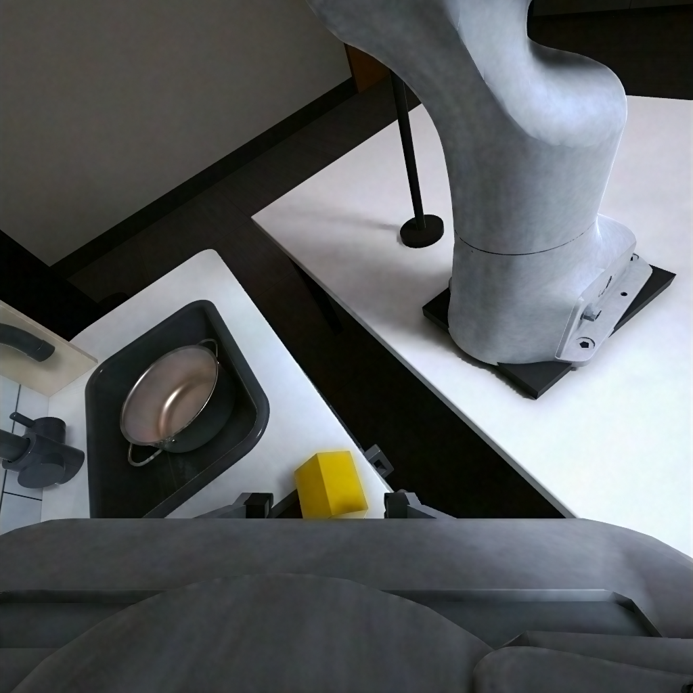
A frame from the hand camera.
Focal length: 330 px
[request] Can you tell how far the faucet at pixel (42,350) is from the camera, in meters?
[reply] around 0.34 meters
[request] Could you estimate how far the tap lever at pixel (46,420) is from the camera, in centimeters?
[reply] around 33 centimeters
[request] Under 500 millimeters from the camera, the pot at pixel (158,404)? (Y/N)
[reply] Y
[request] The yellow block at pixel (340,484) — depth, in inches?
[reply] around 8 inches
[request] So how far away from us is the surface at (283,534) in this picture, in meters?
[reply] around 0.10 meters
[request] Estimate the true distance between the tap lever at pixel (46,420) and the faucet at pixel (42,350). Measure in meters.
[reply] around 0.07 meters
